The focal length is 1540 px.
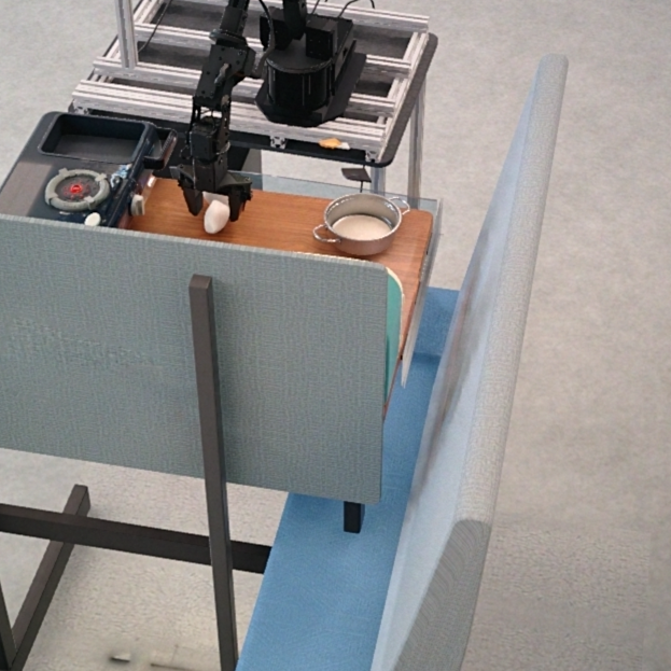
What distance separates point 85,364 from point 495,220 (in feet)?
1.761

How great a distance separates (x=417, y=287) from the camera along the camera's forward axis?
1.947 meters

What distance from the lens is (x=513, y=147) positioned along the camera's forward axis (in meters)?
1.977

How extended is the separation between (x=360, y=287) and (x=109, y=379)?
349 millimetres

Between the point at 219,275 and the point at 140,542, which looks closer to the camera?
the point at 219,275

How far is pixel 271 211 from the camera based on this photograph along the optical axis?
2048mm

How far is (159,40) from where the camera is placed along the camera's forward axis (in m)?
2.374

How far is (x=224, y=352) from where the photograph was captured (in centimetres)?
170.5

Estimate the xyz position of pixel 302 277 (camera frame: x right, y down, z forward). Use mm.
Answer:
(-35, -61, 1607)

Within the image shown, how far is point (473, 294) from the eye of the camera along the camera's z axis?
1.922 metres

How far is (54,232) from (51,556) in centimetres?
93.3

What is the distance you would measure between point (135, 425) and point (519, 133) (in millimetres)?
602

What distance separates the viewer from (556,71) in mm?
1907

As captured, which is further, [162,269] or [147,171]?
[147,171]

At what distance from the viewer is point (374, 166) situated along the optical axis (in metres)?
2.193

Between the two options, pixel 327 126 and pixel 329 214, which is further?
pixel 327 126

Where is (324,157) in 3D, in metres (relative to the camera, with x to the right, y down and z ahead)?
(-0.015, -0.254, 2.205)
